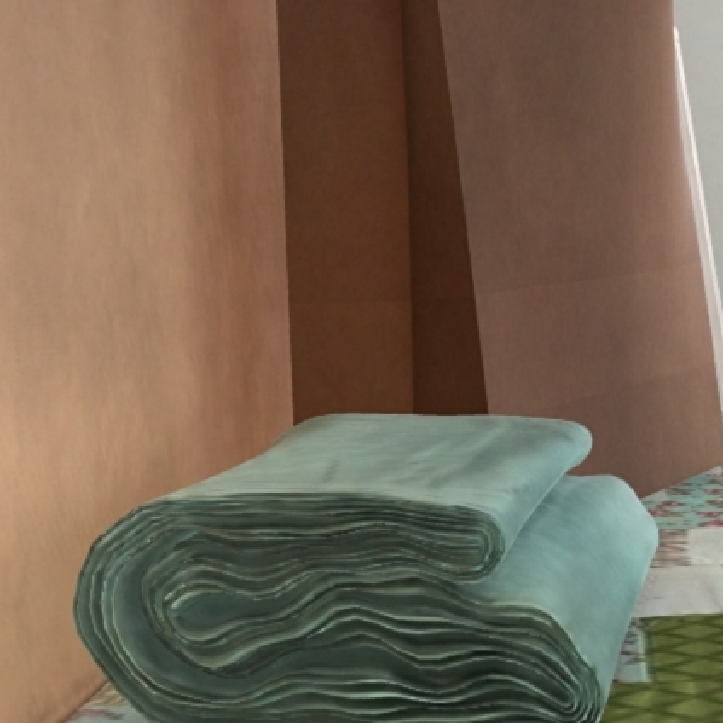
Q: Tell me the distance between the camera and point [655, 98].
1: 32.8 in
2: 66.7 in
A: 1
Q: How far does the light teal folded fabric at [440, 555] lie from the point of view of this shot?
1: 25.9 in
2: 17.5 in
3: 11.8 in
A: 2
Q: Straight-line distance, point [655, 98] to the light teal folded fabric at [440, 555]?
1: 17.3 in
2: 8.2 in
A: 1
Q: Tell me the distance from the viewpoint to point [481, 132].
1: 28.5 in
2: 17.0 in
A: 1
Q: How far back from the lens is point [602, 686]?
1: 17.2 in
2: 10.1 in
A: 1
